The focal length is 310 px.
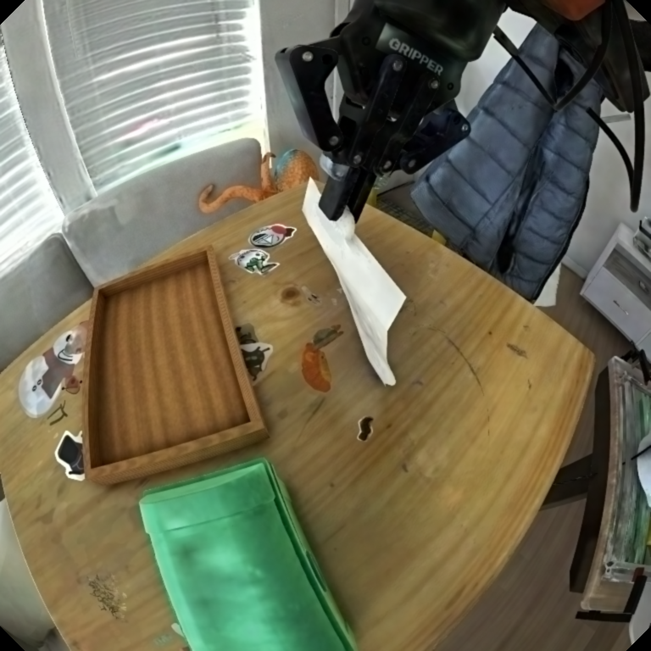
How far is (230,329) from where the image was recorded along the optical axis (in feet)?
0.848

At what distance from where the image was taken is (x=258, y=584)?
0.087m

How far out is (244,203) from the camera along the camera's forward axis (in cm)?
121.8

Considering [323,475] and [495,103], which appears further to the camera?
[495,103]

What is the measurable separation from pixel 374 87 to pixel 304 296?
0.725ft

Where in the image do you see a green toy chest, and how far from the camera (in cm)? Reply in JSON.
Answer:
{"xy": [218, 600], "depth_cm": 8.0}

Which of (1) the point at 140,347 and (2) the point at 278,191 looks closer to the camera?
(1) the point at 140,347

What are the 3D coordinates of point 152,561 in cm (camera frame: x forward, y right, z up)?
(15.5, -13.1, -17.8)

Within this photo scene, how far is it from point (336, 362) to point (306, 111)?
20.0 centimetres

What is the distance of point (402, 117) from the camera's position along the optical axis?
0.446ft

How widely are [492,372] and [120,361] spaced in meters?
0.363

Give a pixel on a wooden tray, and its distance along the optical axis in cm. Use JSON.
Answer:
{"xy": [201, 257], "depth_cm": 33.2}

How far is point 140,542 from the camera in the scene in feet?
0.536

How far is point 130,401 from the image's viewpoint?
0.230 m

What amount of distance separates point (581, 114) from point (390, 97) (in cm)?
54.7

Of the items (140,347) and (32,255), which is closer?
(140,347)

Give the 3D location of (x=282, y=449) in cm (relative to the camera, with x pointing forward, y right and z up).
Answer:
(22.0, -3.3, -9.5)

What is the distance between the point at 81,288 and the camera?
2.991 feet

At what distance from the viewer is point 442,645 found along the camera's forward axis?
0.596 metres
